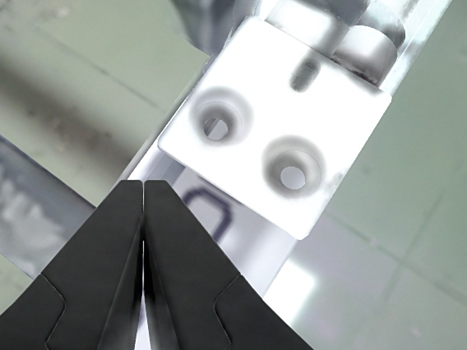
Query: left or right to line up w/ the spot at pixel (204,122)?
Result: Right
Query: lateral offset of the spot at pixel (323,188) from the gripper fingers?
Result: 0.040 m right
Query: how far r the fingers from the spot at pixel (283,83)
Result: 0.053 m
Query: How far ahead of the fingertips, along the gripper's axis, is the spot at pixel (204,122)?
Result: 0.036 m
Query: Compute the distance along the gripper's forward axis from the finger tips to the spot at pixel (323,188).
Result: 0.021 m
